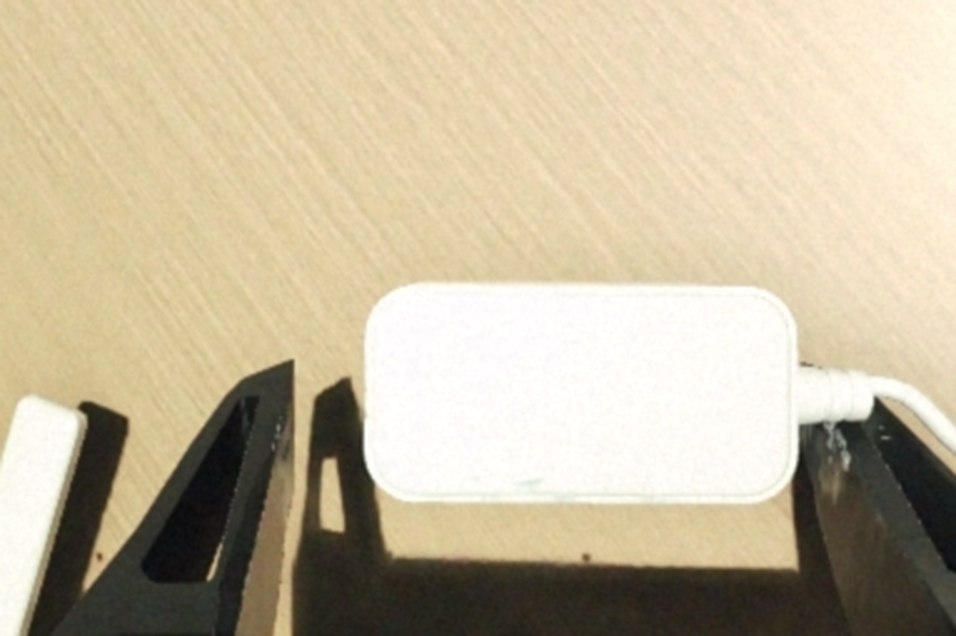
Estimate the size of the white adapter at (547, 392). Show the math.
Actual size ≈ 6.7 cm
Opposite edges: (364, 392), (873, 392)
Size in pixels = 873 - 364 = 509 px
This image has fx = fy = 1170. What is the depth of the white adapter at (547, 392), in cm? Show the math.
Distance from the camera = focal length * actual size / size in pixels = 1170 * 6.7 / 509 = 15.4 cm
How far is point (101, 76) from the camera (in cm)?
23.6
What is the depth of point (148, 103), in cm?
23.2
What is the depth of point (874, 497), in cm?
14.1
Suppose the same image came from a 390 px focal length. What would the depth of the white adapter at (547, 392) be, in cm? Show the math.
Distance from the camera = focal length * actual size / size in pixels = 390 * 6.7 / 509 = 5.1 cm
